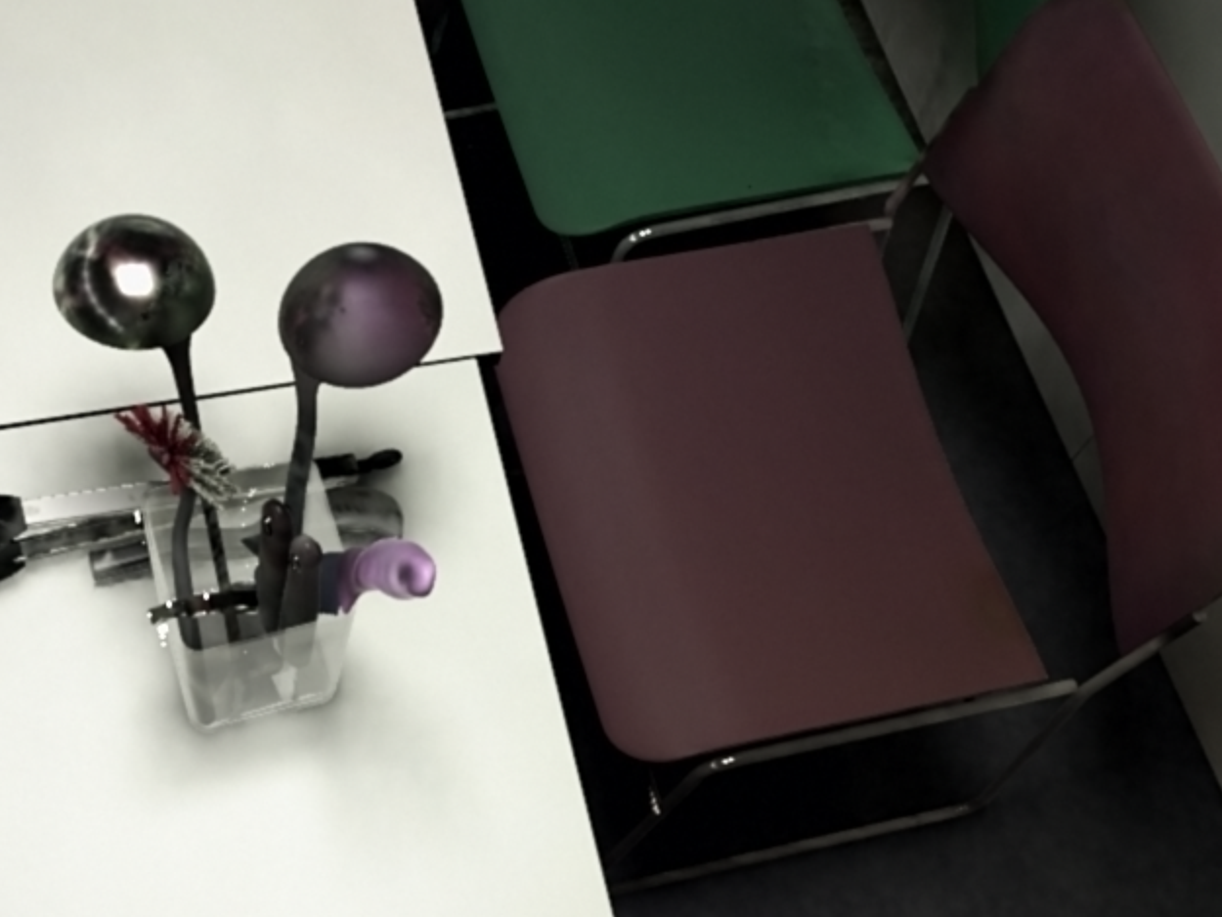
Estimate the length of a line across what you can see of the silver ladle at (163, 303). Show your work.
Actual size ~ 7.0 cm
Edges: (125, 349), (205, 255)
Apparent size = sqrt((205 - 125)**2 + (349 - 255)**2) = 123 px
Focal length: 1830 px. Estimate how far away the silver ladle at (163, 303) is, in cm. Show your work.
Distance = focal length * actual size / apparent size = 1830 * 7.0 / 123 = 104.1 cm
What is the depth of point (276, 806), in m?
1.133
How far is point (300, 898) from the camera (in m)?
1.112
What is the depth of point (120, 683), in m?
1.158
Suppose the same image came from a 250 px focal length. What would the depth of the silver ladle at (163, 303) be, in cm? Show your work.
Distance = focal length * actual size / apparent size = 250 * 7.0 / 123 = 14.2 cm
